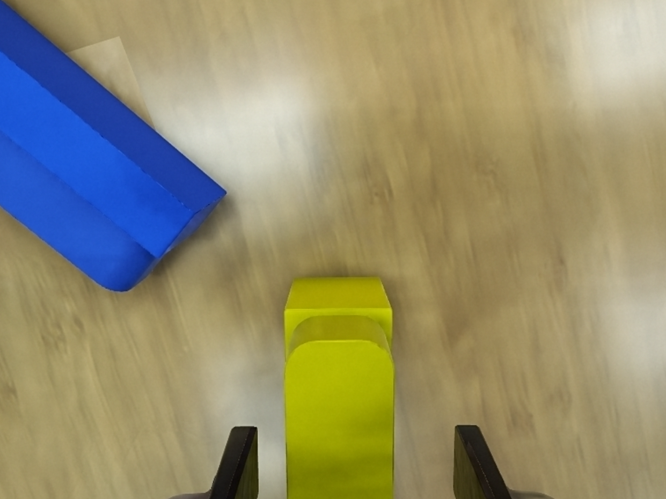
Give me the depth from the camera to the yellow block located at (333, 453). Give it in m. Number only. 0.135
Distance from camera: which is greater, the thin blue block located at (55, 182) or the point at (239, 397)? point at (239, 397)
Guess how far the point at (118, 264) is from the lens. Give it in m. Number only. 0.158
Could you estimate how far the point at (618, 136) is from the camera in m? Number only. 0.178
